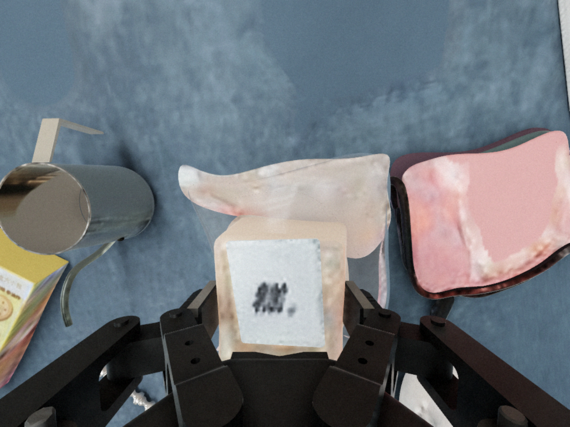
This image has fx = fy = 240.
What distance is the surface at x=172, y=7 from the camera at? About 23.0 cm.
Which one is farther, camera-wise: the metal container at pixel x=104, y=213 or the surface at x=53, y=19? That would be the surface at x=53, y=19.
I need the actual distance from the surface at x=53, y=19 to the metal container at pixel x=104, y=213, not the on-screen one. I get 20.6 cm.
